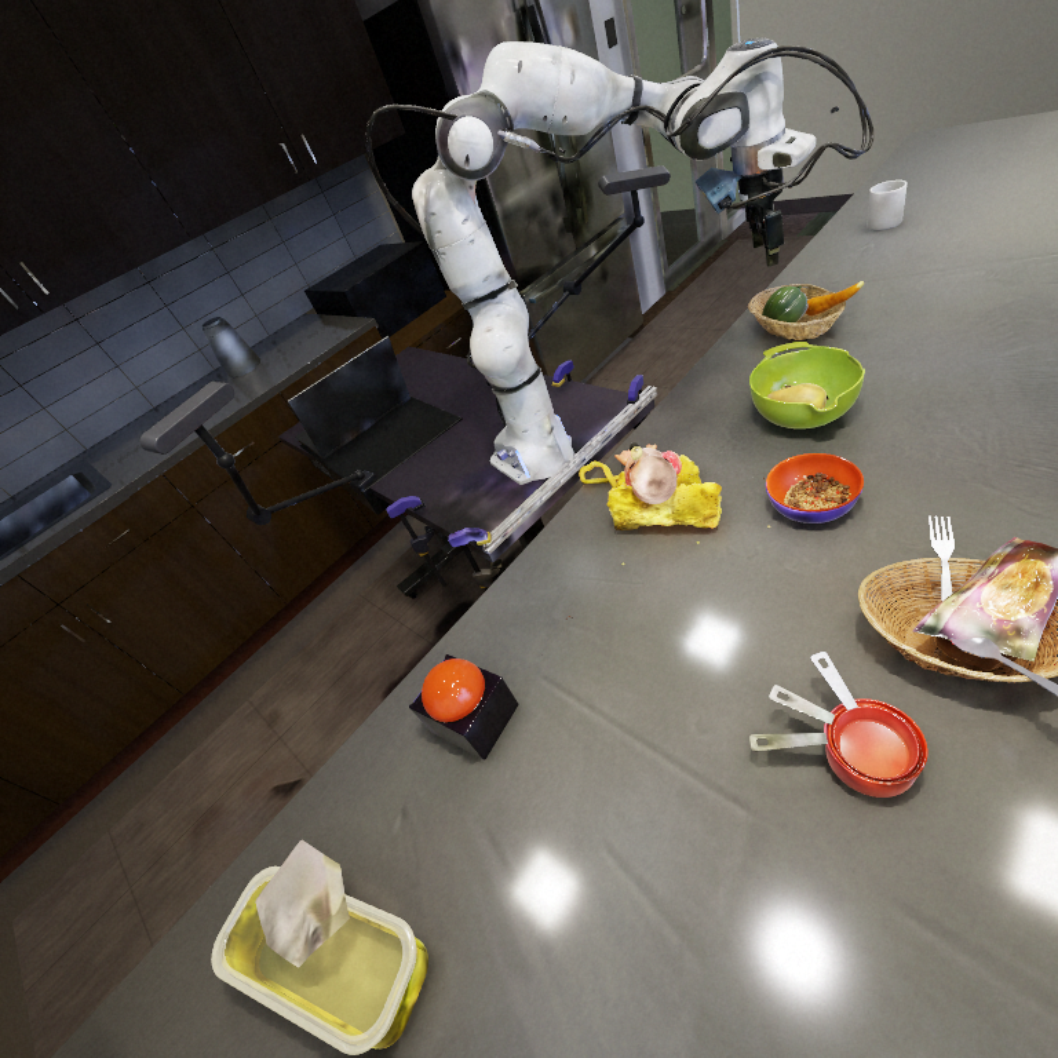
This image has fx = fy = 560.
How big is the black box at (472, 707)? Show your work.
Actual size ≈ 13.5 cm
Opposite edges: (424, 680), (505, 726)
Size in pixels = √((505 - 424)² + (726 - 680)²) = 93 px
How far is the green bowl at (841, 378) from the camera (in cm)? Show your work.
Actual size ≈ 19.0 cm
Opposite edges: (751, 375), (858, 397)
Size in pixels = √((858 - 751)² + (397 - 375)²) = 109 px
Depth = focal length × actual size / size in pixels = 560 × 19.0 / 109 = 97.6 cm
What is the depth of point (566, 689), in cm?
80.0
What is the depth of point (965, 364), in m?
1.027
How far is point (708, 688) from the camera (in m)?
0.736
